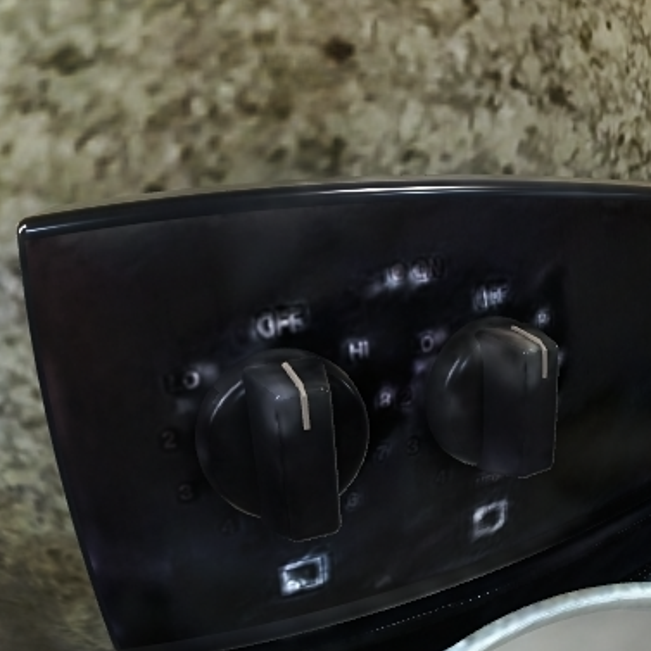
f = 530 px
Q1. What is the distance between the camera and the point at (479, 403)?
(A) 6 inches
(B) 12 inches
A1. (A)

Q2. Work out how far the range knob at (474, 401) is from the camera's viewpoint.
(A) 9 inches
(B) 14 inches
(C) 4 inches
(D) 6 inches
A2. (D)

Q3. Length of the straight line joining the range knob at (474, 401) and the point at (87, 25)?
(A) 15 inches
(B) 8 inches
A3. (B)

